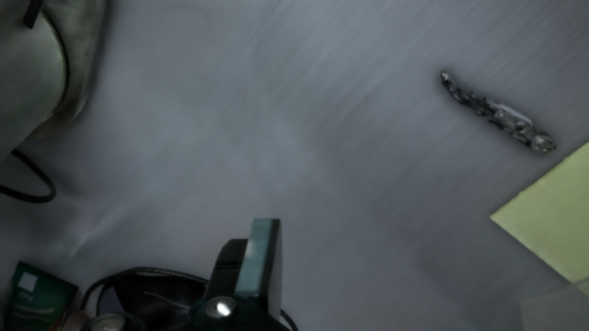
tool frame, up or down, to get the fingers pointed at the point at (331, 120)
down
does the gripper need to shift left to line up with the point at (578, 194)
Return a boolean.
False
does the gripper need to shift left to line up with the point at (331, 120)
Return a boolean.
True
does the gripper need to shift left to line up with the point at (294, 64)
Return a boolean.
True
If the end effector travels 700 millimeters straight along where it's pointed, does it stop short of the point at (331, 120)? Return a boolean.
False
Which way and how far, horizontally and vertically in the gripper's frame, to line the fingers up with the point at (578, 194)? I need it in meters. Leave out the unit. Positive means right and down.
(0.194, 0.141)
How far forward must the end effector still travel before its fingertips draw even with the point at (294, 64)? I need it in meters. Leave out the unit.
0.356
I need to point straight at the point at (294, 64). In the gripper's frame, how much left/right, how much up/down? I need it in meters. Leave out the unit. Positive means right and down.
(-0.056, 0.027)
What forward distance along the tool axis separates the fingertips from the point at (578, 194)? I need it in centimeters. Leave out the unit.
36.2
